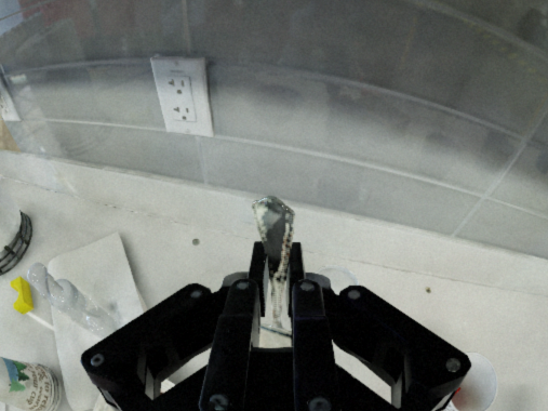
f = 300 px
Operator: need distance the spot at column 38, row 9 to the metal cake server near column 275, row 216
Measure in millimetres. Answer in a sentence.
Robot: The spot at column 38, row 9 and the metal cake server near column 275, row 216 are 446 mm apart.
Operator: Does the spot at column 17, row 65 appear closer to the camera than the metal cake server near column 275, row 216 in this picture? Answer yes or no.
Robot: No
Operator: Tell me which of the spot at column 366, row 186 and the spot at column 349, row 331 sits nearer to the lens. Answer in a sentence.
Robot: Of the spot at column 366, row 186 and the spot at column 349, row 331, the one in front from the camera's view is the spot at column 349, row 331.
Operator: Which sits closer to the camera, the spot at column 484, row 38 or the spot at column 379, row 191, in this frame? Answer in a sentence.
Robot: Of the spot at column 484, row 38 and the spot at column 379, row 191, the shallower in depth is the spot at column 484, row 38.
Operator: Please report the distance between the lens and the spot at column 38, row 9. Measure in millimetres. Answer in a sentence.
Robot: The spot at column 38, row 9 sits 258 mm from the camera.
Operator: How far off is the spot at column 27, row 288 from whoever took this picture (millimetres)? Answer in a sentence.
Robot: Measured from the camera, the spot at column 27, row 288 is 424 mm away.
